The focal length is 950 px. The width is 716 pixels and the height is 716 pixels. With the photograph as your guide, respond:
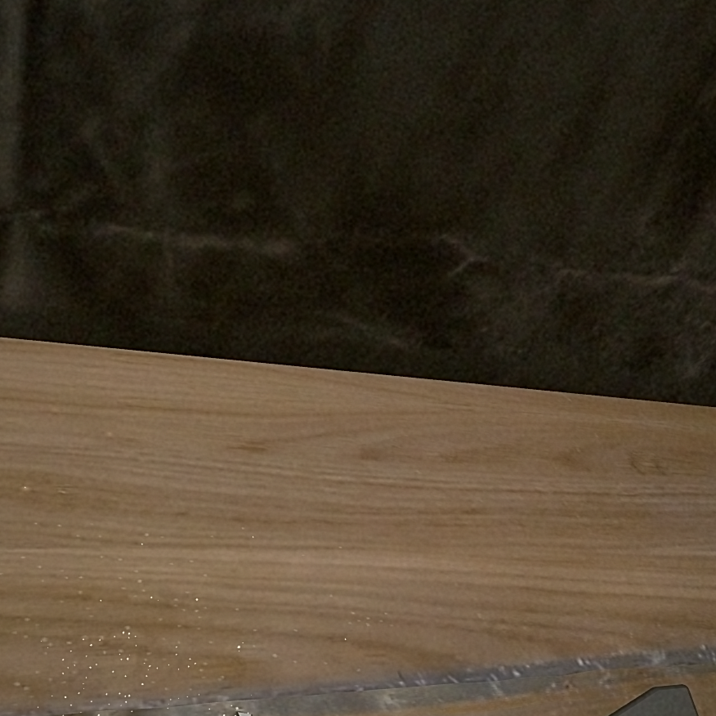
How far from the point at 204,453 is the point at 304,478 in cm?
6.1

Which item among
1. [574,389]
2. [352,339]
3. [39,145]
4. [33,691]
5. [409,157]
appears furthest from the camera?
[574,389]

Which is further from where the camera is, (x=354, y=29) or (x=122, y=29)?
(x=354, y=29)

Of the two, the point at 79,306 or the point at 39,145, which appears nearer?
the point at 39,145

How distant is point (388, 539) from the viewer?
55.4cm

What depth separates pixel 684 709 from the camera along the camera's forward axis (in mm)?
223

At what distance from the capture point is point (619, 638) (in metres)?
0.555

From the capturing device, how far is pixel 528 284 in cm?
73.3

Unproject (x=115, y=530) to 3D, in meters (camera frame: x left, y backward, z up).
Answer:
(0.123, -0.487, -0.087)

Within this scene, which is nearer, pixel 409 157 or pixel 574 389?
pixel 409 157

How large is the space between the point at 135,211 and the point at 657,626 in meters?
0.399

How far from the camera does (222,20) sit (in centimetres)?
51.8

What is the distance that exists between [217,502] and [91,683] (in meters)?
0.136

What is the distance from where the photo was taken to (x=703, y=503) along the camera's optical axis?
710 mm

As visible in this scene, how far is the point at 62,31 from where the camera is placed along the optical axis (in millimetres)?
486

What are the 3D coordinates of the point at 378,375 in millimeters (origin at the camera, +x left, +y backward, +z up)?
(-15, -696, -13)

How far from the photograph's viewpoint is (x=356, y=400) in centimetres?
65.9

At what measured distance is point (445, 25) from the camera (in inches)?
22.50

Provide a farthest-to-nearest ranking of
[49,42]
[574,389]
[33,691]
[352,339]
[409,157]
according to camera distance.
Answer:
1. [574,389]
2. [352,339]
3. [409,157]
4. [49,42]
5. [33,691]

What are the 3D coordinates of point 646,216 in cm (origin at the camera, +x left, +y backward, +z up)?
(-22.4, -73.7, 11.0)

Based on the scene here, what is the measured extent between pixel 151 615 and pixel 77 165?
252 millimetres

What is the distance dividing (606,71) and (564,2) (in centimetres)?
6.5

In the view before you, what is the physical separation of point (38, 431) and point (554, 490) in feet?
1.114
